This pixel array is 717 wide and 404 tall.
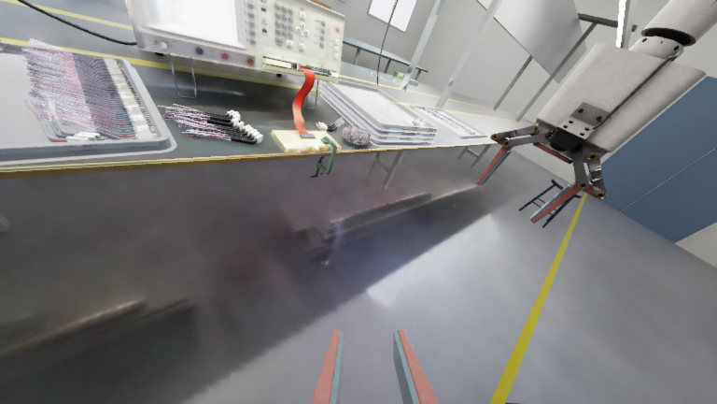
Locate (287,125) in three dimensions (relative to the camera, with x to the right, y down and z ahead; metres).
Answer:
(-0.178, -0.190, 0.532)

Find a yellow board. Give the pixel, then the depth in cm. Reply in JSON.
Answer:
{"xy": [285, 142], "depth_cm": 44.8}

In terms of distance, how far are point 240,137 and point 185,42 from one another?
0.634 ft

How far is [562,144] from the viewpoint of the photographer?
9.21 inches

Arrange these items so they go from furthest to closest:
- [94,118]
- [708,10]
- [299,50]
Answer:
[299,50], [94,118], [708,10]

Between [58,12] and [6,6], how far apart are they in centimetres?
8.9

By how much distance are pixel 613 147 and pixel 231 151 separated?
0.53 meters

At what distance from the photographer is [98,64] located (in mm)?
437

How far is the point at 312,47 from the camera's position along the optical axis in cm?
53.3

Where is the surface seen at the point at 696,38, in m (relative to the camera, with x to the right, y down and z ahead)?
(0.303, -0.146, 0.191)

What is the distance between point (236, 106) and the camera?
52.2 centimetres

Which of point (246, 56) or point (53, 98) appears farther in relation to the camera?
point (246, 56)

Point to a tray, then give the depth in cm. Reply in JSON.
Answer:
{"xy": [374, 104], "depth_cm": 77.4}

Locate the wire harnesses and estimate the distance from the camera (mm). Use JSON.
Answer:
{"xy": [107, 92], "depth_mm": 381}

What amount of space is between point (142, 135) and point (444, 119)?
124.7cm

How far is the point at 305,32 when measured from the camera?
0.51 meters

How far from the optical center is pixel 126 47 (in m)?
0.56

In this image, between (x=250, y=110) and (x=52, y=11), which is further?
(x=52, y=11)

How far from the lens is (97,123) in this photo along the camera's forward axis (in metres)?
0.31

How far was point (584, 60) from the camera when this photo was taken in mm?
232

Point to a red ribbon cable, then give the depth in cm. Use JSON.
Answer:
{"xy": [307, 89], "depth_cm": 52.0}
